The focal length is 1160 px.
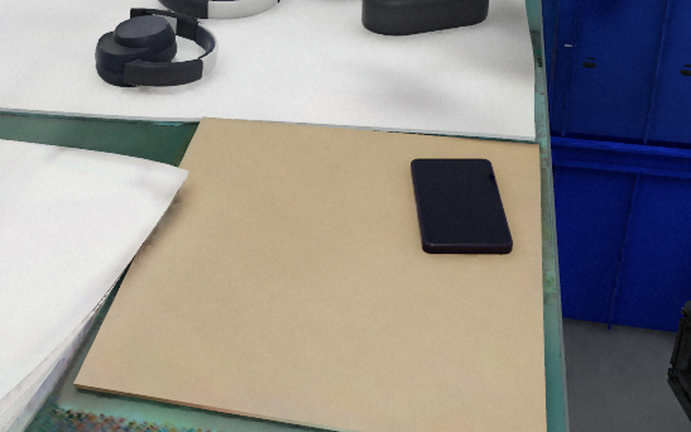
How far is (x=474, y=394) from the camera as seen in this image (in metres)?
0.860

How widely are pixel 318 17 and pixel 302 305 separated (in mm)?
665

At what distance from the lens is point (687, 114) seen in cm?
197.7

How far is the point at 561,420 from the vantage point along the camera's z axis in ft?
2.776

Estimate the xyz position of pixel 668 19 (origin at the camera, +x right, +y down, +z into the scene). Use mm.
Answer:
(507, -308, 1901)

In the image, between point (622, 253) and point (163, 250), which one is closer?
point (163, 250)

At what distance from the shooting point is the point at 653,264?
211.8 cm

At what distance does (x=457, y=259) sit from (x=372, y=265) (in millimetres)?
76

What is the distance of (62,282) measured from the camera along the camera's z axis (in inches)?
37.45

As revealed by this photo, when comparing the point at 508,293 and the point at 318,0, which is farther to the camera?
the point at 318,0

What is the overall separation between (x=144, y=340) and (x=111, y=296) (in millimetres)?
82

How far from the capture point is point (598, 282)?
7.085ft

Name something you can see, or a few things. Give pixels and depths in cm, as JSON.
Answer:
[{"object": "cardboard sheet", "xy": [321, 273], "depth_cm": 99.6}, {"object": "black phone", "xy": [451, 216], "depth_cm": 106.8}]

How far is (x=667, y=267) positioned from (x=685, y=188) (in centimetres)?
16.1

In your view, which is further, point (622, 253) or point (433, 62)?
point (622, 253)

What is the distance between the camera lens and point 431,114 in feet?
4.191

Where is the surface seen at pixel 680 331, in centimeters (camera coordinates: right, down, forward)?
(45.8, 16.0, 162.7)

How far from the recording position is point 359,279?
38.96 inches
